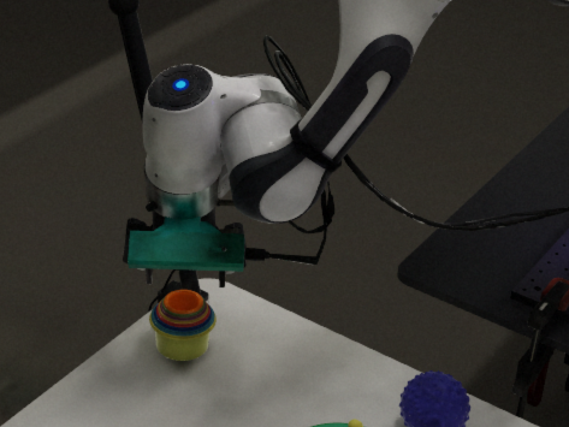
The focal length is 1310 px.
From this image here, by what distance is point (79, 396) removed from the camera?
1622mm

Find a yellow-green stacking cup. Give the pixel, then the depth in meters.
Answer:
(170, 344), 1.673 meters

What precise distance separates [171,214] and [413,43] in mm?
354

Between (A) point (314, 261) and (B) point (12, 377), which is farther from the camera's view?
(B) point (12, 377)

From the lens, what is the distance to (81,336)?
2.677m

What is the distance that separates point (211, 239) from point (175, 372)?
26.1cm

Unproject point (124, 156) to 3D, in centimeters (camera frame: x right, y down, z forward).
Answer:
(-39.9, -14.1, 326.9)

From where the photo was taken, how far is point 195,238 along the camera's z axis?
4.868 ft

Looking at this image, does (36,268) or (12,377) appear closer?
(12,377)

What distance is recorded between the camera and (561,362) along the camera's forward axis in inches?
106.28

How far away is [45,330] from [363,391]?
1183mm

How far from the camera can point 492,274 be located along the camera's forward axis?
5.611 feet

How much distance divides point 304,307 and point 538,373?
119.4 centimetres

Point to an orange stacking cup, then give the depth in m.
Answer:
(172, 302), 1.692 m

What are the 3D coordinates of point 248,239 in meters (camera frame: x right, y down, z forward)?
(-0.083, 0.061, 3.001)

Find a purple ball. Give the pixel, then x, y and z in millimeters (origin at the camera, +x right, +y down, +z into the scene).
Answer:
(426, 393), at (169, 214, 1548)

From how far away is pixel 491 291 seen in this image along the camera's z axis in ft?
5.508

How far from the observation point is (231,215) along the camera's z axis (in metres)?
3.079

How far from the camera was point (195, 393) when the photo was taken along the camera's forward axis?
5.377ft

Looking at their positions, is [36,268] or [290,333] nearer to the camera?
[290,333]
